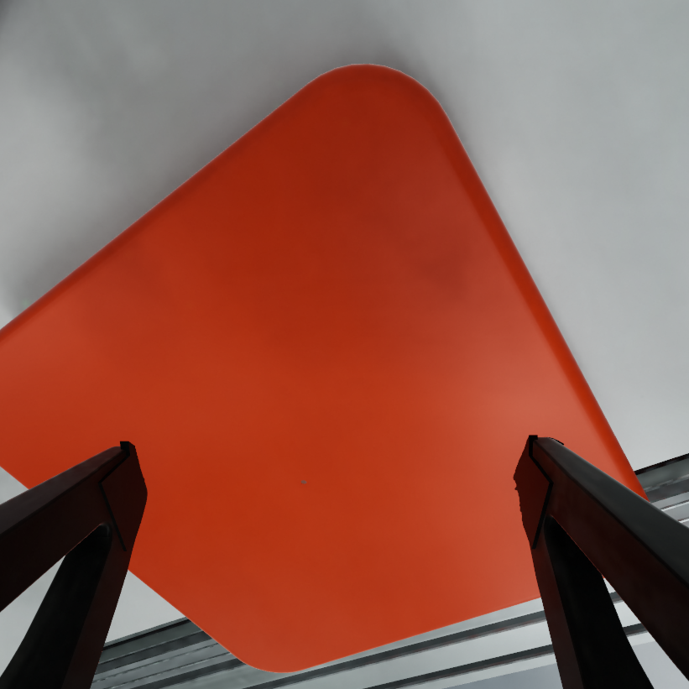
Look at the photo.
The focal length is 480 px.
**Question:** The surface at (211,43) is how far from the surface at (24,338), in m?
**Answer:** Approximately 0.109 m.

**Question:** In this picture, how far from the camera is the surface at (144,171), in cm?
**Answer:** The depth is 17.9 cm.

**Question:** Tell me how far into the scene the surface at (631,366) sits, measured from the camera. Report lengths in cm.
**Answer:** About 19.2 cm from the camera.

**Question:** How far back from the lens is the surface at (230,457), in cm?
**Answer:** Roughly 16.3 cm from the viewpoint.

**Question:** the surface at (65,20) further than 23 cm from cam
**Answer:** nope

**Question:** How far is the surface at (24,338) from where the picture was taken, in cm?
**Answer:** 14.9 cm, roughly.

